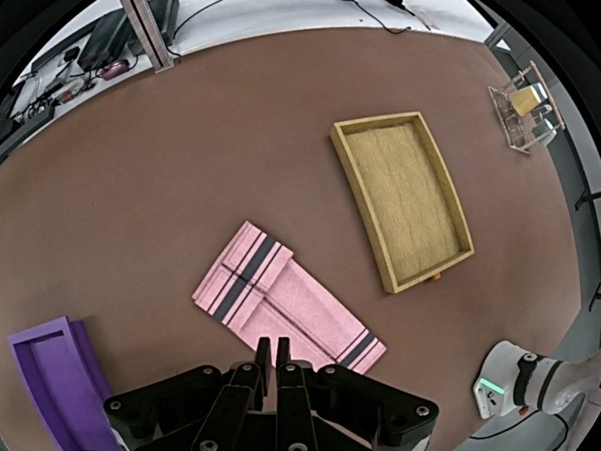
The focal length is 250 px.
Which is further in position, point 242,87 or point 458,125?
point 458,125

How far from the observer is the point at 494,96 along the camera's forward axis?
588 millimetres

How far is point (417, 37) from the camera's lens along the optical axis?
0.580 meters

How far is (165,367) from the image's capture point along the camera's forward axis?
1.171ft

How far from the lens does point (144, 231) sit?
39.4 cm

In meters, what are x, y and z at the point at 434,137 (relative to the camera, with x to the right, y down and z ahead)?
(0.315, -0.207, 0.507)

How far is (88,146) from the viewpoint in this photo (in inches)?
15.82

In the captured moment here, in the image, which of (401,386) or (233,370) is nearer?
(233,370)

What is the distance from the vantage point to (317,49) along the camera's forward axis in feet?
1.674

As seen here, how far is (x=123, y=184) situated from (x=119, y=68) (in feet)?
1.076

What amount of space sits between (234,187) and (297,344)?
0.291 m

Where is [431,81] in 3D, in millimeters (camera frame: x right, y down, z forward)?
(363, -393, 544)

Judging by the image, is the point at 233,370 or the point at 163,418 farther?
the point at 233,370

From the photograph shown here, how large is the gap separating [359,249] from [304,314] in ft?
0.491

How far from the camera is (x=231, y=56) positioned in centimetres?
47.9

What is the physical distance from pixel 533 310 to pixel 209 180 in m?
0.912

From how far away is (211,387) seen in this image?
9.2cm

